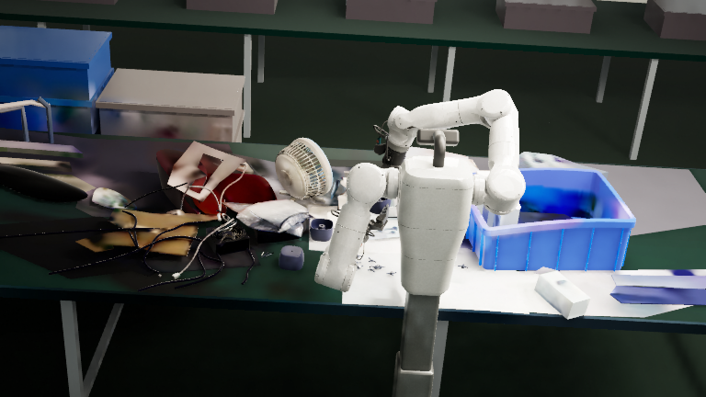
Is it the case that the brown cardboard sheet at (121, 239) lies farther from the camera than the surface at (0, 53)? Reply YES or NO. -> NO.
How far back from the lens is the white table fan at (286, 165)? -> Its depth is about 12.1ft.
Taking depth into account, what's the distance between the brown cardboard sheet at (121, 239) and the white table fan at (286, 165)? -> Roughly 2.3ft.
How far away from the viewer does the surface at (177, 302) sit? -> 10.4ft.
Is the surface at (414, 316) or is the surface at (185, 159) the farther one from the camera? -> The surface at (185, 159), I'd say.
So how far away from us is the surface at (615, 260) in this picture? -> About 11.3ft.
I need to know: is the surface at (504, 243) over 20ft from the camera? Reply YES or NO. -> NO.
The surface at (366, 306) is how far from the camera? -> The surface at (366, 306) sits about 10.4ft away.
